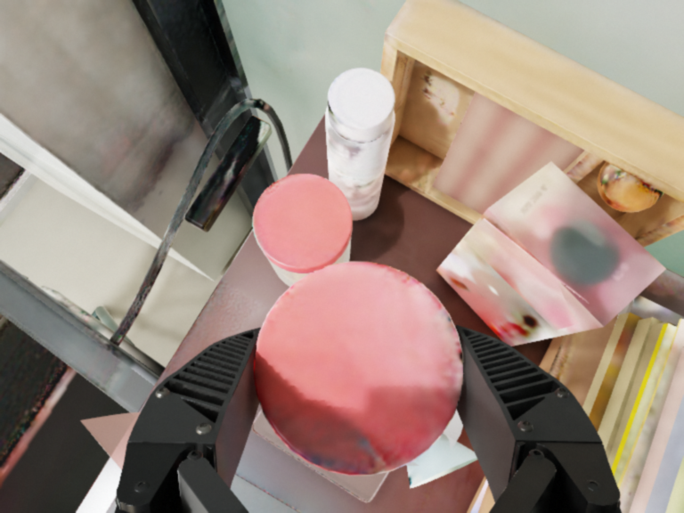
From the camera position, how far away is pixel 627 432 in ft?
1.107

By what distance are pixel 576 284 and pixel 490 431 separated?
17.8 cm

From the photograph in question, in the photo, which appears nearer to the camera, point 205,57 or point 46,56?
point 46,56

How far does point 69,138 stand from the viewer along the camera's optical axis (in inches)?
22.14

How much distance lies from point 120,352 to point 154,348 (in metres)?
0.678

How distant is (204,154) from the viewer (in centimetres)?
62.2

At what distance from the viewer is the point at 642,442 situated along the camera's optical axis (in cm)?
33.1

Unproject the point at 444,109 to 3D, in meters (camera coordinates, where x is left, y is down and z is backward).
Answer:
(-0.082, -0.117, -0.426)

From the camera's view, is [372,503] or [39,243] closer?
[372,503]

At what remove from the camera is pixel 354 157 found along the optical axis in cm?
35.8

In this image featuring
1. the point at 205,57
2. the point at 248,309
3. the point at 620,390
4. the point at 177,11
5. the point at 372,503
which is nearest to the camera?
the point at 620,390

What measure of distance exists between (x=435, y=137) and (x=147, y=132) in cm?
39.5

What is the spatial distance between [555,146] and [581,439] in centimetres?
24.4

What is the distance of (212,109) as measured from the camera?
74.5cm

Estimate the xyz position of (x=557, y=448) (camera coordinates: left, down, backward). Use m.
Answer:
(-0.053, 0.047, -0.132)

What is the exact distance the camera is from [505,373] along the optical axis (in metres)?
0.163

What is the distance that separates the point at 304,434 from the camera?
173 mm

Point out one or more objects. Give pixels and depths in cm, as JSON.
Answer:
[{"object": "pink box", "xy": [527, 280], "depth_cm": 33.0}]
